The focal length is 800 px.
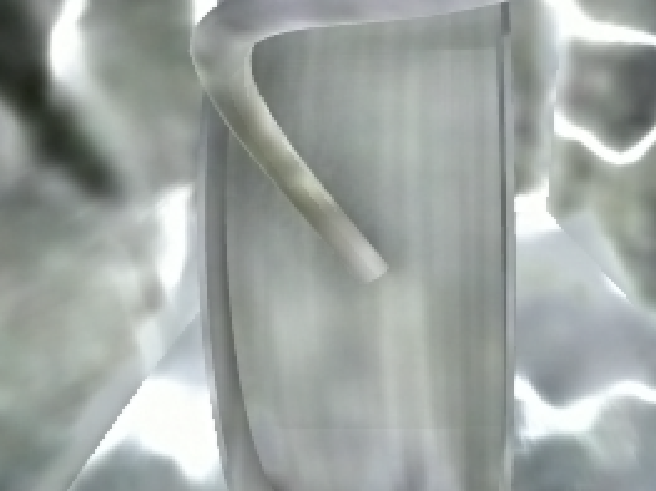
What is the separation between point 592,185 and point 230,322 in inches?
3.42

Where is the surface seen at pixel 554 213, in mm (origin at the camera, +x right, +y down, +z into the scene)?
(44, -6, 147)

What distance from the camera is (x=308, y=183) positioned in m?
0.069

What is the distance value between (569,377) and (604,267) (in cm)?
2.4

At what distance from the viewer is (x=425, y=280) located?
0.074m

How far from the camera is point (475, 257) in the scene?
0.240 ft

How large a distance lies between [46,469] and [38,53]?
7.9cm

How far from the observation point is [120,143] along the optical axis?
0.469 ft

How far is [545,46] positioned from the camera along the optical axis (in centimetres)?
12.8

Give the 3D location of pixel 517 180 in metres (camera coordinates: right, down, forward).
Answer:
(0.036, -0.012, 0.145)

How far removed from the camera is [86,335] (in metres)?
0.158

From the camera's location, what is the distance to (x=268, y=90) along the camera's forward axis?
0.080 m

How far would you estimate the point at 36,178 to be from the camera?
14.1cm
